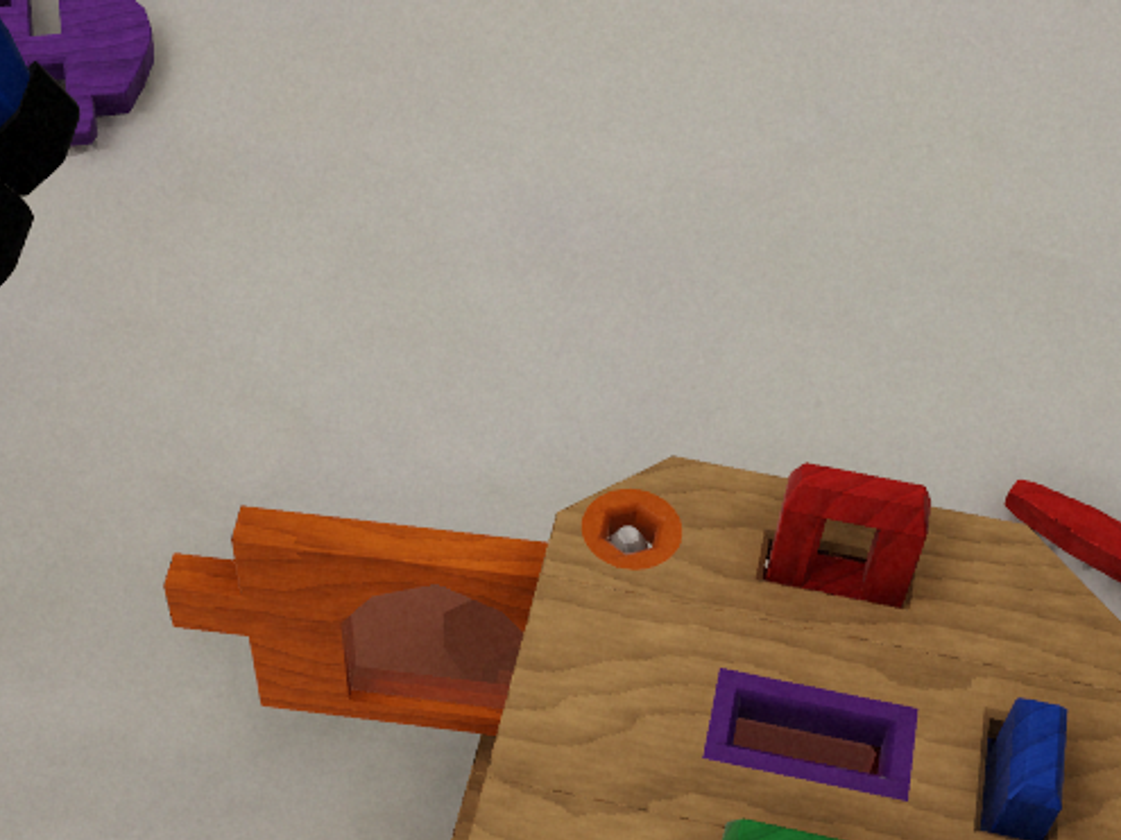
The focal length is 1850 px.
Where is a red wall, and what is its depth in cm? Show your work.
Location: (906, 540)
Opposite edges: (779, 519), (921, 548)
Apparent size = √((921 - 779)² + (548 - 519)²) = 145 px
True size ≈ 2.0 cm
Distance = focal length × true size / apparent size = 1850 × 2.0 / 145 = 25.5 cm
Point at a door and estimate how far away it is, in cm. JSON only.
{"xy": [445, 648], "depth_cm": 30.4}
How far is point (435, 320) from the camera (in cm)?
41.8
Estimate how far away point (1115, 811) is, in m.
0.249
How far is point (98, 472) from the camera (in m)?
0.389
